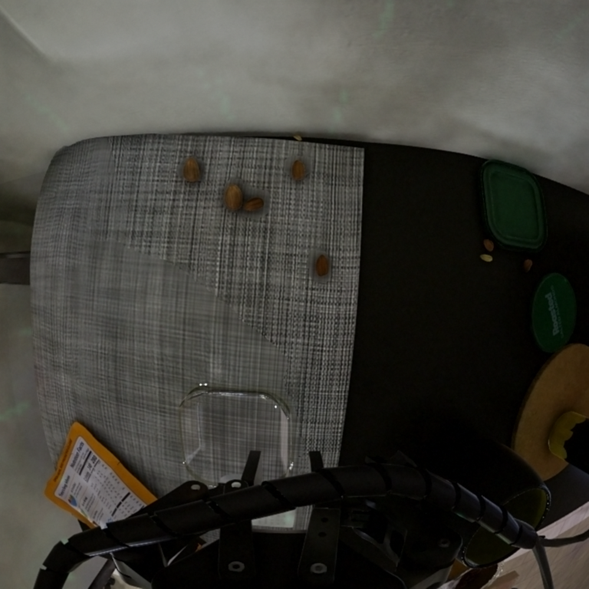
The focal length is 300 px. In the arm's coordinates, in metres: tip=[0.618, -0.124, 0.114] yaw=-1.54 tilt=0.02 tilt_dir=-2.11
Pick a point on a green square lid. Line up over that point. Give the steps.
Green square lid: pixel (526, 217)
Going straight down, the gripper lands at: (286, 434)
Error right in the picture ≈ 0.252 m
Error up in the picture ≈ 0.187 m
Picture right, in the arm's axes = (cos(yaw), sin(yaw)) = (cos(-1.54), sin(-1.54)) = (0.031, -1.000)
Picture up, in the arm's axes = (-sin(yaw), cos(yaw)) = (1.000, 0.031)
Move = error right · picture right + error up · picture up = 0.252 · (0.031, -1.000) + 0.187 · (1.000, 0.031) = (0.195, -0.246) m
Target = tip + move = (0.618, -0.124) + (0.195, -0.246) = (0.813, -0.370) m
Length of the move = √(0.195² + (-0.246)²) = 0.314 m
Lined up to begin with (within 0.02 m)? 0.314 ≥ 0.02, so no
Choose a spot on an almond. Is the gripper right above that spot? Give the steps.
Almond: pixel (233, 192)
Going straight down, the gripper lands at: (286, 434)
Error right in the picture ≈ -0.043 m
Error up in the picture ≈ 0.188 m
Picture right, in the arm's axes = (cos(yaw), sin(yaw)) = (cos(-1.54), sin(-1.54)) = (0.031, -1.000)
Picture up, in the arm's axes = (-sin(yaw), cos(yaw)) = (1.000, 0.031)
Move = error right · picture right + error up · picture up = -0.043 · (0.031, -1.000) + 0.188 · (1.000, 0.031) = (0.187, 0.049) m
Target = tip + move = (0.618, -0.124) + (0.187, 0.049) = (0.805, -0.075) m
Length of the move = √(0.187² + 0.049²) = 0.193 m
Lined up (within 0.02 m)? 0.193 ≥ 0.02, so no
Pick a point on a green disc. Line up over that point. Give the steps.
Green disc: pixel (552, 287)
Going straight down, the gripper lands at: (286, 434)
Error right in the picture ≈ 0.288 m
Error up in the picture ≈ 0.114 m
Picture right, in the arm's axes = (cos(yaw), sin(yaw)) = (cos(-1.54), sin(-1.54)) = (0.031, -1.000)
Picture up, in the arm's axes = (-sin(yaw), cos(yaw)) = (1.000, 0.031)
Move = error right · picture right + error up · picture up = 0.288 · (0.031, -1.000) + 0.114 · (1.000, 0.031) = (0.123, -0.284) m
Target = tip + move = (0.618, -0.124) + (0.123, -0.284) = (0.741, -0.408) m
Length of the move = √(0.123² + (-0.284)²) = 0.309 m
Lined up to begin with (within 0.02 m)? 0.309 ≥ 0.02, so no
